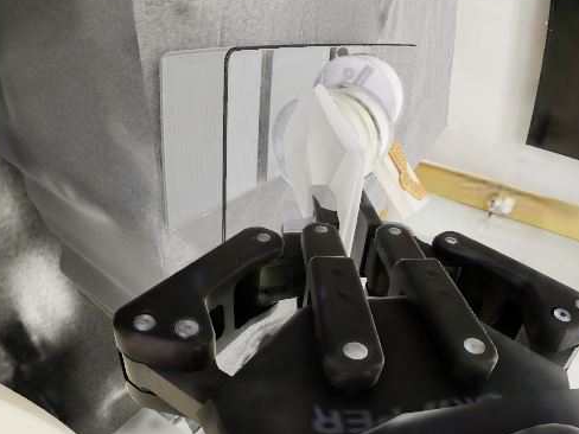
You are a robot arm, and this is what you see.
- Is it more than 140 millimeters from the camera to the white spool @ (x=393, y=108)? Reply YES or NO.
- YES.
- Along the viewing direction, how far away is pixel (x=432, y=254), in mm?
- It's roughly 128 millimeters from the lens.
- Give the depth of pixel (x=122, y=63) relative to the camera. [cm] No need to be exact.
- 21 centimeters, roughly.
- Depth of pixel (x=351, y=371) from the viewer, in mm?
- Somewhere near 71 millimeters.
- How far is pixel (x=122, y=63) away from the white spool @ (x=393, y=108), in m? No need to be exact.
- It's about 0.22 meters.
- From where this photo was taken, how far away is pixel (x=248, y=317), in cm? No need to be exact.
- I'd estimate 12 centimeters.
